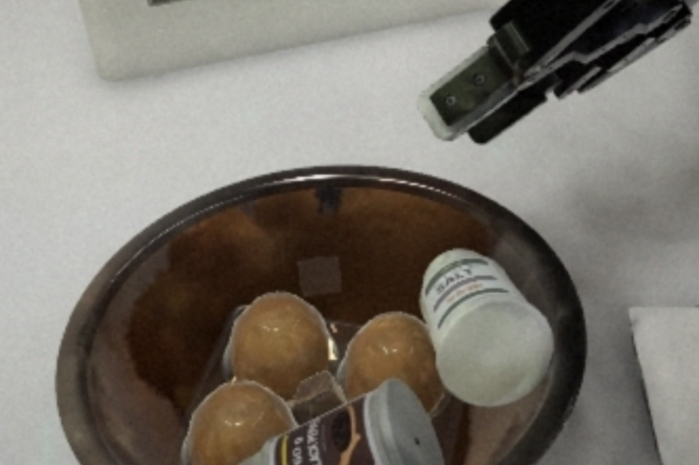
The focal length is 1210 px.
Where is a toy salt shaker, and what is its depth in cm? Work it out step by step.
Pixel: (500, 331)
Opposite edges: (436, 366), (520, 293)
Size in the image = √((520 - 436)² + (366 - 293)²) = 111 px
Real size ≈ 4.2 cm
Distance = focal length × real size / size in the image = 1210 × 4.2 / 111 = 45.8 cm
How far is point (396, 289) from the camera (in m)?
0.540
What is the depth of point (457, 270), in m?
0.472
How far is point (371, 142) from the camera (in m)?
0.665
